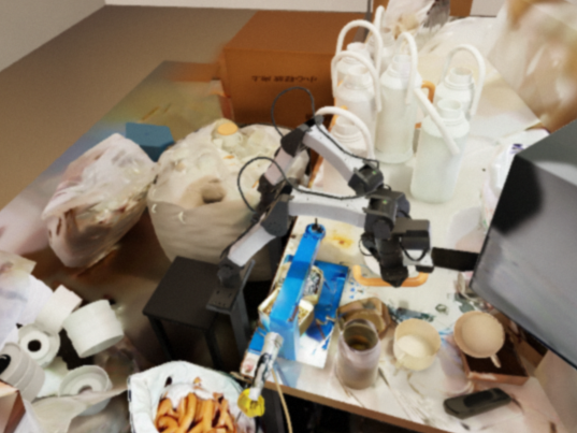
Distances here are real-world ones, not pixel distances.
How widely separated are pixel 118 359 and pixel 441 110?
54.69 inches

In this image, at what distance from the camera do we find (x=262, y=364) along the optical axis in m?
1.02

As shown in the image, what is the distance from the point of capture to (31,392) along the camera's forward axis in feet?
4.31

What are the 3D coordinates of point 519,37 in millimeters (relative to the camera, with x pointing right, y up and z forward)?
(1071, 836, 2151)

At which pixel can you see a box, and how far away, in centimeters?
[556,56], 192.4 centimeters

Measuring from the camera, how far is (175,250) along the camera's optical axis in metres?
2.03

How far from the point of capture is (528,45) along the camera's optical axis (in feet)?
6.84

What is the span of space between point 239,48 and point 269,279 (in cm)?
124.8

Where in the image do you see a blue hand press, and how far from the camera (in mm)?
[329, 301], 1322 mm

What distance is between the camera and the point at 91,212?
191.9cm

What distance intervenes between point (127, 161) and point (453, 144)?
4.696ft

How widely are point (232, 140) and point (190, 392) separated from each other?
1.22m

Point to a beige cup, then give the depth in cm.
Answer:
[410,351], 120.3 cm

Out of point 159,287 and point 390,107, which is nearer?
point 390,107

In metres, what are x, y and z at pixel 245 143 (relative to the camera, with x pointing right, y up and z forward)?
(-0.217, 0.364, 2.229)

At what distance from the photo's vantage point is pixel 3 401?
0.97 metres

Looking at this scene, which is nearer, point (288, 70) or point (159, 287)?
point (159, 287)

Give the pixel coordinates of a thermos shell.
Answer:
[443,171]

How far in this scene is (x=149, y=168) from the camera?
2030 mm

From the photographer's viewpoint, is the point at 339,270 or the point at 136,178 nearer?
the point at 339,270

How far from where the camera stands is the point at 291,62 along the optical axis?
238.6 cm
